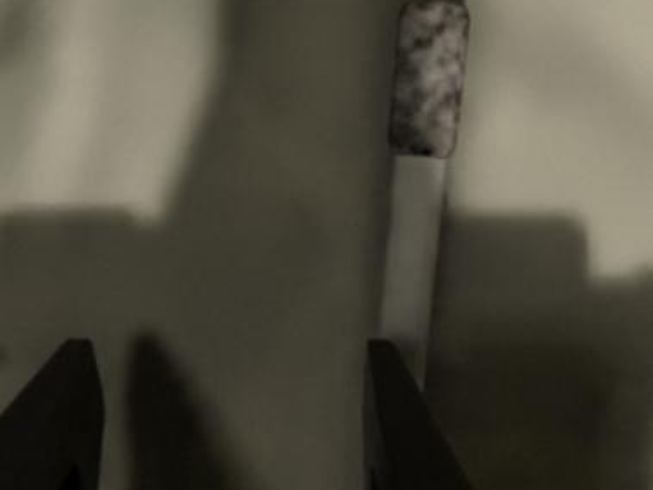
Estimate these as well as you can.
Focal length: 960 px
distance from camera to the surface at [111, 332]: 14cm
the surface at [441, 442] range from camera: 10cm
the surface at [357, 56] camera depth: 13cm
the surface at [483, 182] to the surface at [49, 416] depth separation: 3cm
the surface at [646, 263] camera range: 13cm
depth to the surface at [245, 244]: 13cm
